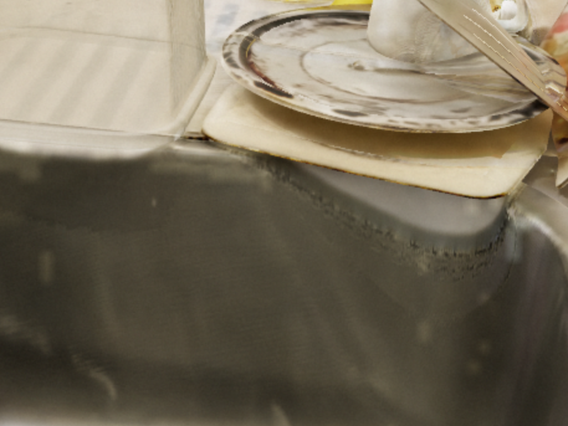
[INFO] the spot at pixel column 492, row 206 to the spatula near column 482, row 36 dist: 10.4 centimeters
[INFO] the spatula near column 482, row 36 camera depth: 61.1 centimeters
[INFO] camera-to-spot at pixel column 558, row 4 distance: 72.5 centimeters
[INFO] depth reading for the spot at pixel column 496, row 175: 58.2 centimeters
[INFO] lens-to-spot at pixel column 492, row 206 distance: 59.3 centimeters
